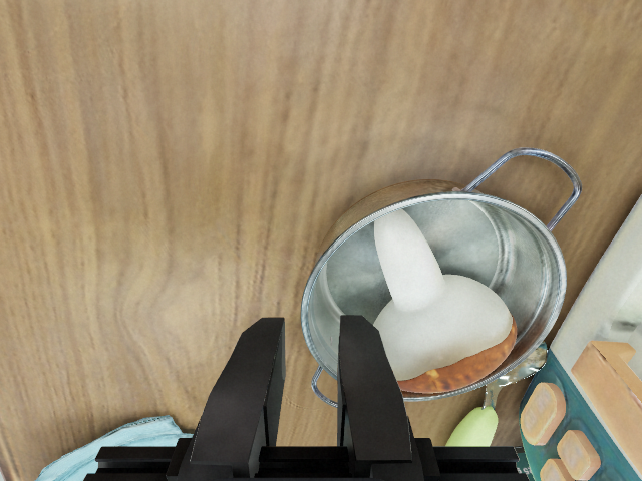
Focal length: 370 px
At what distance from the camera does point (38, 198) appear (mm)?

About 150 mm from the camera.

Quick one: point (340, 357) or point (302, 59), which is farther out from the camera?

Farther: point (302, 59)

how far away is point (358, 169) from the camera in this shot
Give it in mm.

148 mm, roughly.

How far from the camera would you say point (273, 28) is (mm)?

The depth is 123 mm.

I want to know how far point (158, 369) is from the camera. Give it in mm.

Depth: 198 mm.

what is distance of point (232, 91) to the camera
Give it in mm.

Depth: 133 mm.

